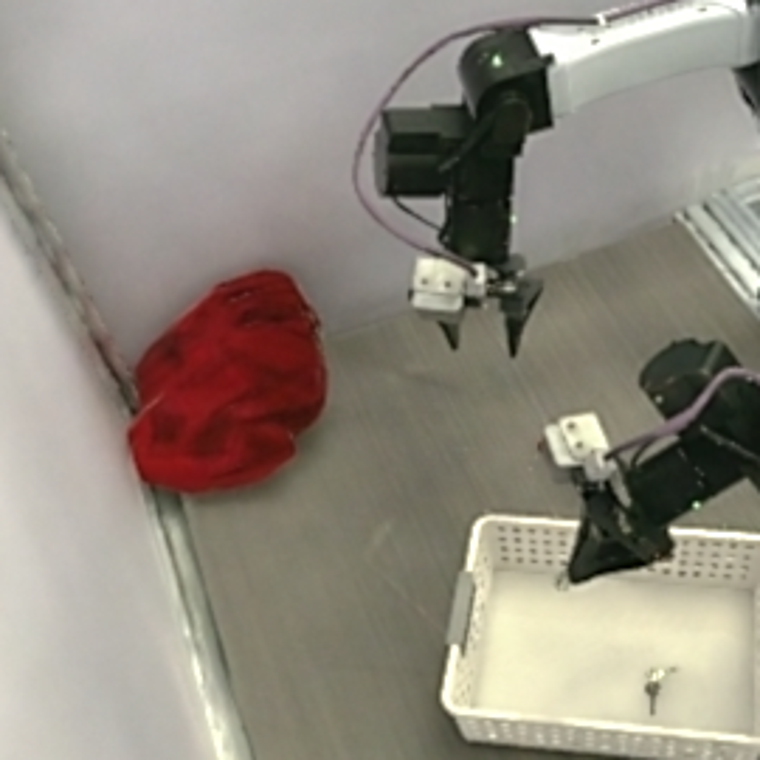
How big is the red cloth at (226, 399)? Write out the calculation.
Actual size ≈ 22.8 cm
Opposite edges: (211, 287), (239, 486)
Size in the image = √((239 - 211)² + (486 - 287)²) = 201 px
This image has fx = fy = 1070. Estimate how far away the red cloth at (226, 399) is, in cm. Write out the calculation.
Depth = focal length × actual size / size in the image = 1070 × 22.8 / 201 = 121.4 cm
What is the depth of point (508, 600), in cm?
108.5
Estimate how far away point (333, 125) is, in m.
1.115
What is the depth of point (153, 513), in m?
1.217
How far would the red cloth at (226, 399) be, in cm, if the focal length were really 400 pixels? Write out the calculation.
Depth = focal length × actual size / size in the image = 400 × 22.8 / 201 = 45.4 cm
